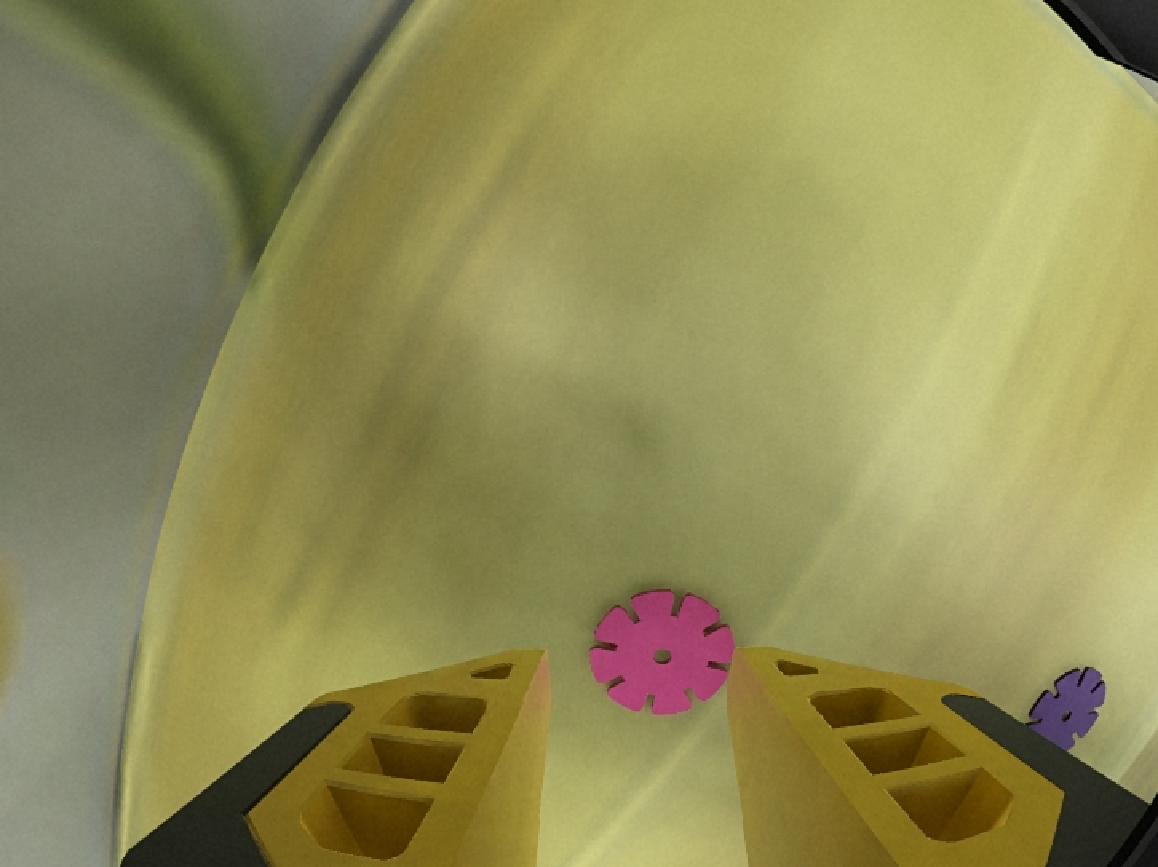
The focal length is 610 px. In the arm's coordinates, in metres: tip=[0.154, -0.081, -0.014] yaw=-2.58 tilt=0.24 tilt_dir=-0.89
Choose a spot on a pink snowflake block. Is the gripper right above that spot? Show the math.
Pink snowflake block: pixel (634, 652)
Where the gripper would land: (635, 581)
Offset right in the image: about 0.000 m
Offset up in the image: about -0.017 m
Image right, in the arm's axes = (cos(yaw), sin(yaw)) = (cos(-2.58), sin(-2.58)) = (-0.846, -0.533)
Image up, in the arm's axes = (-sin(yaw), cos(yaw)) = (0.533, -0.846)
Move = offset right * image right + offset up * image up = 0.000 * (-0.846, -0.533) + (-0.017) * (0.533, -0.846) = (-0.009, 0.014) m
New position = tip + move = (0.154, -0.081) + (-0.009, 0.014) = (0.145, -0.067) m
Distance to move = sqrt((-0.009)^2 + 0.014^2) = 0.017 m
Lined up (within 0.02 m)? 0.017 < 0.02, so yes
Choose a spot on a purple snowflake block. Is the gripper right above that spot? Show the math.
Purple snowflake block: pixel (1046, 716)
Where the gripper would land: (635, 581)
Offset right in the image: about 0.122 m
Offset up in the image: about -0.052 m
Image right, in the arm's axes = (cos(yaw), sin(yaw)) = (cos(-2.58), sin(-2.58)) = (-0.846, -0.533)
Image up, in the arm's axes = (-sin(yaw), cos(yaw)) = (0.533, -0.846)
Move = offset right * image right + offset up * image up = 0.122 * (-0.846, -0.533) + (-0.052) * (0.533, -0.846) = (-0.131, -0.021) m
New position = tip + move = (0.154, -0.081) + (-0.131, -0.021) = (0.023, -0.102) m
Distance to move = sqrt((-0.131)^2 + (-0.021)^2) = 0.133 m
Lined up (within 0.02 m)? 0.133 >= 0.02, so no
